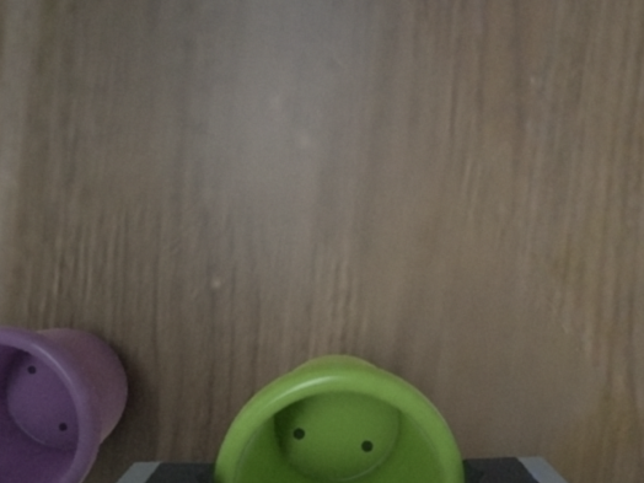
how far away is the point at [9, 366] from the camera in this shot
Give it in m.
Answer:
0.165 m
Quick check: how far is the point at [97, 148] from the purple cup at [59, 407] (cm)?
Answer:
9.7 cm
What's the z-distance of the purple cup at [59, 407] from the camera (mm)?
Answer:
164 mm
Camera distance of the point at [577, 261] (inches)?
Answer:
6.2 in
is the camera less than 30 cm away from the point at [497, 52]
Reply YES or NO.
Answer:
YES
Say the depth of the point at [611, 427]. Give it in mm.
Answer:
157 mm
